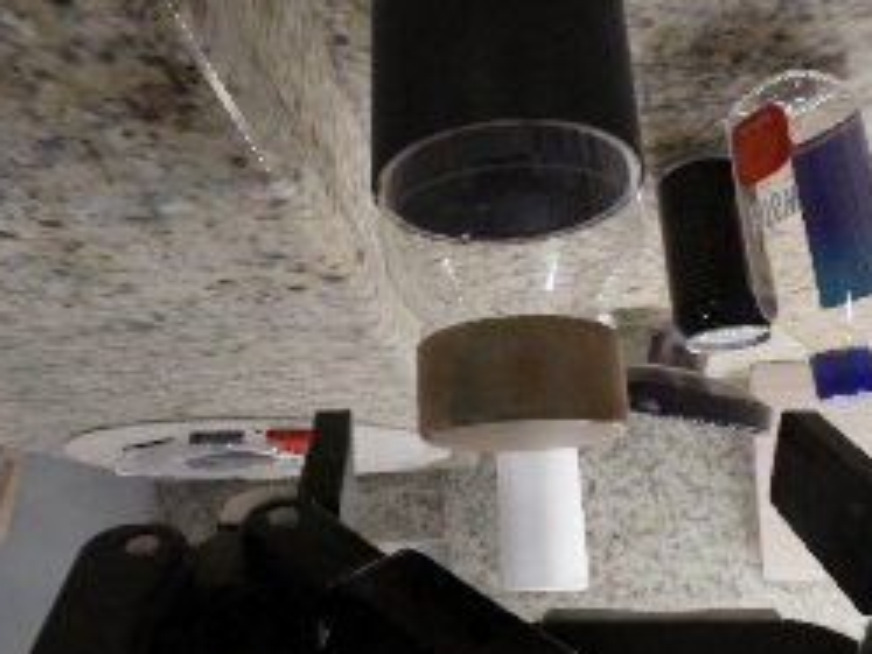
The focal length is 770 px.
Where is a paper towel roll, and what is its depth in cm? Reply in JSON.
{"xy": [527, 494], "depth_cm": 96.8}
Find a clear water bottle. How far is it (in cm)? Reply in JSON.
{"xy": [845, 246], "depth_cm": 38.2}
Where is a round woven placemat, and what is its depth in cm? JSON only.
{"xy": [246, 424], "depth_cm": 73.9}
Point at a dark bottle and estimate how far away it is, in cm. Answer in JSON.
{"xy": [502, 106], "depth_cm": 17.0}
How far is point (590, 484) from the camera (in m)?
1.123
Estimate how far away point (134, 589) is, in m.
0.093
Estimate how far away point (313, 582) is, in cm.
9.5
